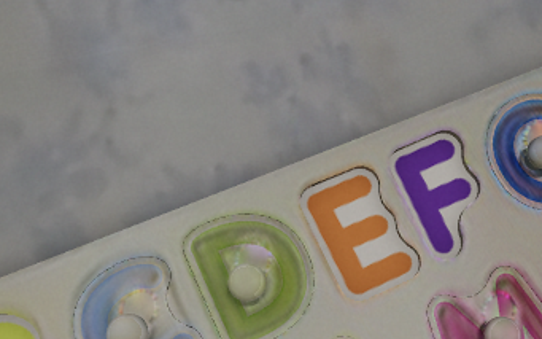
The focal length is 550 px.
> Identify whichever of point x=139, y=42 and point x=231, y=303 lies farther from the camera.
point x=139, y=42
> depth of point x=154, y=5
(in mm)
234
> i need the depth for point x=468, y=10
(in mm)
230
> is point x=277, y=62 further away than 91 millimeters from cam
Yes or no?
Yes.
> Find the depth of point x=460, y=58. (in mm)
223
